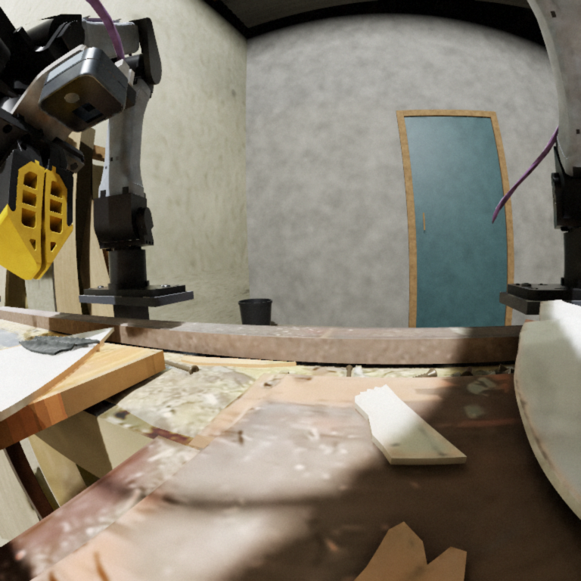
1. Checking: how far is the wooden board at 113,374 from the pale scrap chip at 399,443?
4.4 inches
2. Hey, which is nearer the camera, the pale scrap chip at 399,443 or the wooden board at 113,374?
the pale scrap chip
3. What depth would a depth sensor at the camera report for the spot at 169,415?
3.9 inches
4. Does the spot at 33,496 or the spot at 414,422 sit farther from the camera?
the spot at 33,496
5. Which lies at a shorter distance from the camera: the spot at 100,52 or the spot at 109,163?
the spot at 100,52
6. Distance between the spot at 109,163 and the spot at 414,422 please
18.4 inches
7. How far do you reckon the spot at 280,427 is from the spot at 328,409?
0.8 inches
